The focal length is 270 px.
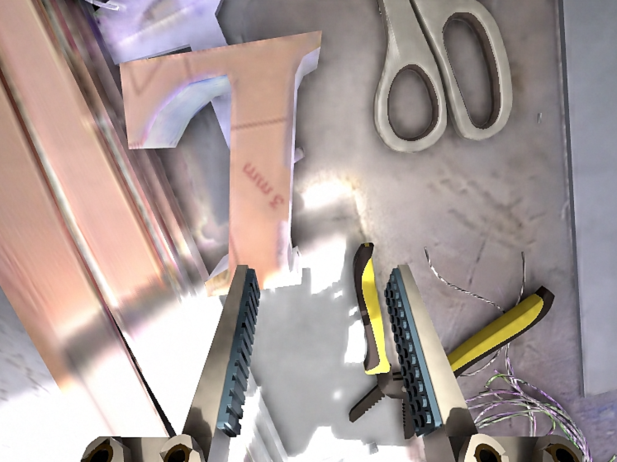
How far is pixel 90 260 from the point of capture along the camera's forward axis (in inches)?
6.67

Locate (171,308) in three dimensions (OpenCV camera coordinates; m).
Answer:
(-0.090, 0.051, 0.181)

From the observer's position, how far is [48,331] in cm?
17.4

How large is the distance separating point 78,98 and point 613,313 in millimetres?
381

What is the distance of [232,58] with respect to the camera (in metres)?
0.122

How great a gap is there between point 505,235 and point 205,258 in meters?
0.212

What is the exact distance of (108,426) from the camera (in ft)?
0.661

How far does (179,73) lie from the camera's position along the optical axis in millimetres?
123

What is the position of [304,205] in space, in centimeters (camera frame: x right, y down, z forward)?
(-0.3, -1.7, 18.4)

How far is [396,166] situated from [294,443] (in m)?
0.258

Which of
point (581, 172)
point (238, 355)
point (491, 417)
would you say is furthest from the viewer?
point (491, 417)

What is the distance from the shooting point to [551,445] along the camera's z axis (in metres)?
0.067

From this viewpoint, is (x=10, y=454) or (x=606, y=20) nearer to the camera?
(x=606, y=20)

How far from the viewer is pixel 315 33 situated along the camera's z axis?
0.391 ft

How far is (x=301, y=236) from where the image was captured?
0.191 meters

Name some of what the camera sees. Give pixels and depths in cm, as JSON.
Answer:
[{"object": "brown plank", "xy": [142, 293], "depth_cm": 17.7}, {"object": "cream-handled scissors", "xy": [419, 40], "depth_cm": 14.8}]

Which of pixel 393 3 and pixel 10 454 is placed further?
pixel 10 454

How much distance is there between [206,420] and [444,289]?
0.184m
